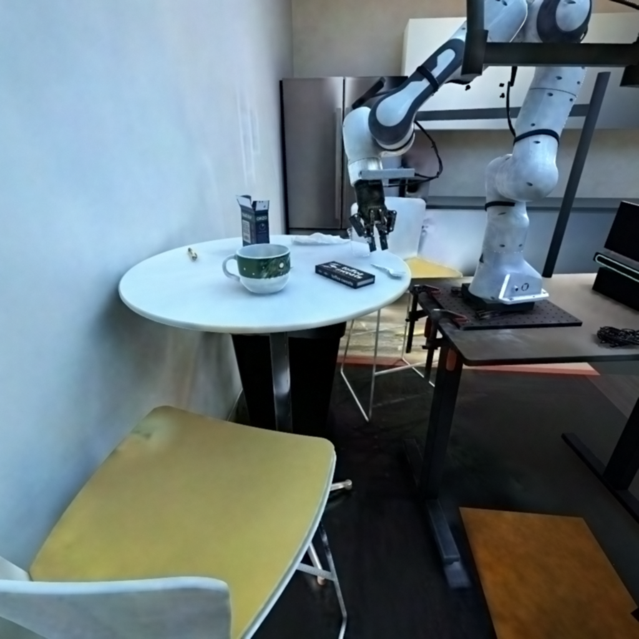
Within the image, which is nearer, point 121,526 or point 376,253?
point 121,526

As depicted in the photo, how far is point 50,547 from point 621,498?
191.2 cm

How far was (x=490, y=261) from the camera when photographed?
1042mm

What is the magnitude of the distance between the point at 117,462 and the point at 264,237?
2.237 ft

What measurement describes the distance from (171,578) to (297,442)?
1.702 ft

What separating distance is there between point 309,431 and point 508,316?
3.677ft

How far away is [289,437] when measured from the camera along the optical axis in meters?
0.793

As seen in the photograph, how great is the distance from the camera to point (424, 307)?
3.840 feet

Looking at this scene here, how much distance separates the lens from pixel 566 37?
0.764 meters

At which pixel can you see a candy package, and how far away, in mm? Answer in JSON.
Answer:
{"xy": [350, 279], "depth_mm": 842}

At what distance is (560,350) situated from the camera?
0.910 m

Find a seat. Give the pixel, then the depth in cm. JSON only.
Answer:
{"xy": [247, 516], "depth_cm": 64.6}

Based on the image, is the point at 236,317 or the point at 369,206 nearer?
the point at 236,317

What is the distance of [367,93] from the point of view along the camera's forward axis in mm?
1547

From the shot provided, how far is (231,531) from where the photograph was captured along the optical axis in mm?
624

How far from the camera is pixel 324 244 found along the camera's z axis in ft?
4.003

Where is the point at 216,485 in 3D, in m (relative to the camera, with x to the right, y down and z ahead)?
(-0.200, 0.323, 0.704)

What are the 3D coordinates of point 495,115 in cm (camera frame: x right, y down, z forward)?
(64.2, -74.5, 132.1)

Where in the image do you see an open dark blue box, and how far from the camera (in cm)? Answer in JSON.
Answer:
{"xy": [250, 234], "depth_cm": 109.0}

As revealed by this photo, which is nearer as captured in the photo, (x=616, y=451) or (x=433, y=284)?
(x=433, y=284)
